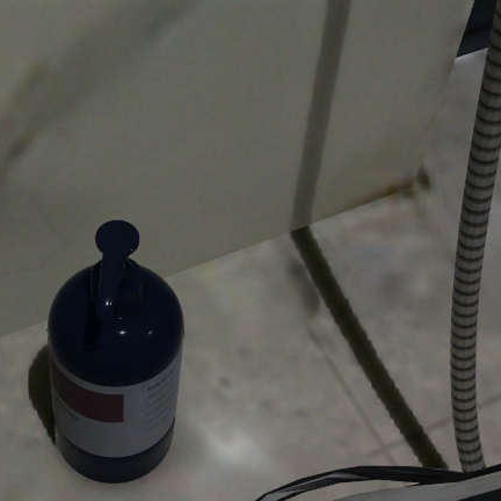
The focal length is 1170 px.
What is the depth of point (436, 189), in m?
0.85
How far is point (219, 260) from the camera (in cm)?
79.3
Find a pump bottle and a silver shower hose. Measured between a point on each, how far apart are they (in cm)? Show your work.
Pump bottle: at (123, 368), depth ≈ 58.5 cm
Silver shower hose: at (464, 326), depth ≈ 59.9 cm
Offset in the image plane ≈ 17.5 cm
Depth offset = 59.9 - 58.5 = 1.4 cm
Total distance = √(offset in the image plane² + depth offset²) = √(17.5² + 1.4²) = 17.6 cm
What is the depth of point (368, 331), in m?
0.77
